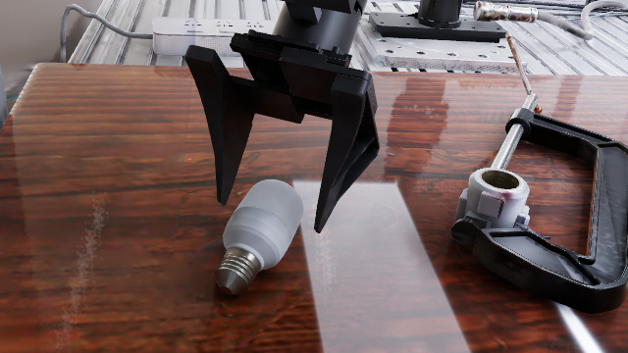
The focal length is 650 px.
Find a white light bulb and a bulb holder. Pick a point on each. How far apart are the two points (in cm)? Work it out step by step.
White light bulb: at (255, 240), depth: about 44.7 cm
Bulb holder: at (492, 198), depth: about 49.2 cm
Difference across the image: about 17.8 cm
Depth difference = 49.2 - 44.7 = 4.5 cm
Total distance = sqrt(difference across the image^2 + depth difference^2) = sqrt(17.8^2 + 4.5^2) = 18.4 cm
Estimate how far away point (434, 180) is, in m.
0.618
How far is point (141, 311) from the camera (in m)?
0.429
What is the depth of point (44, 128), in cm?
63.8
